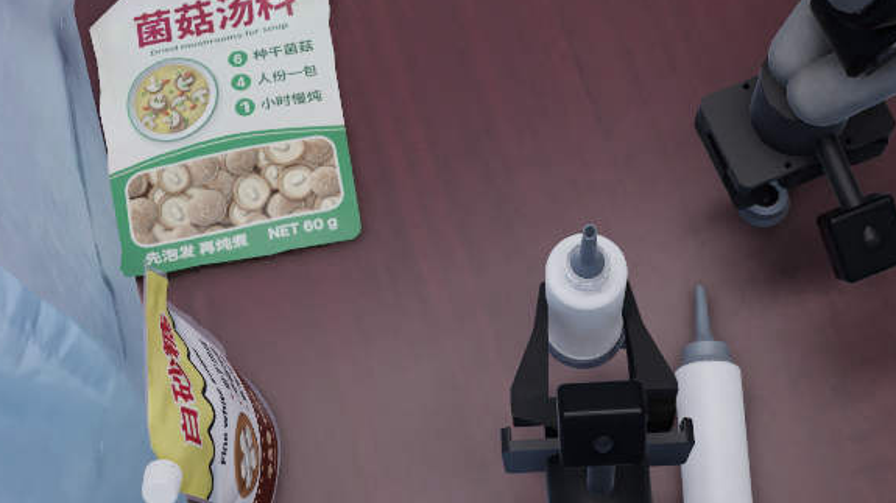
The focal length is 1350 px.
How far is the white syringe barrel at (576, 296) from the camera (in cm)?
73.6
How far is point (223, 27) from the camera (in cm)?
104.6
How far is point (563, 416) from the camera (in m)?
0.637
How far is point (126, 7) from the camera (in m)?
1.061
